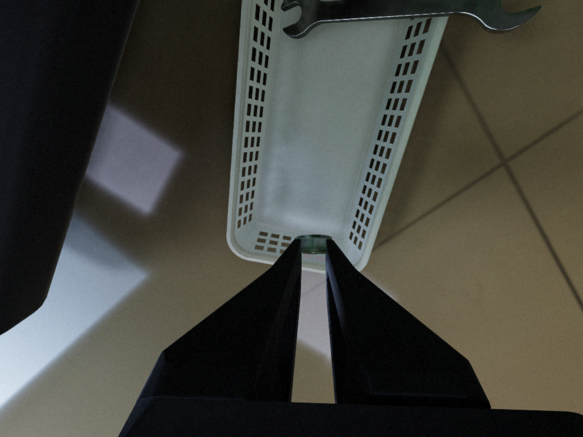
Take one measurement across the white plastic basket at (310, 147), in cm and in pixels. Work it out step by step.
Physical span ~ 12.9 cm
Opposite edges: (233, 128), (406, 144)
Span in the image = sqrt((406 - 233)**2 + (144 - 128)**2) = 174 px
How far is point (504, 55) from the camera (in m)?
0.205
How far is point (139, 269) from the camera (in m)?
0.300
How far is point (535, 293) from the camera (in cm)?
29.3
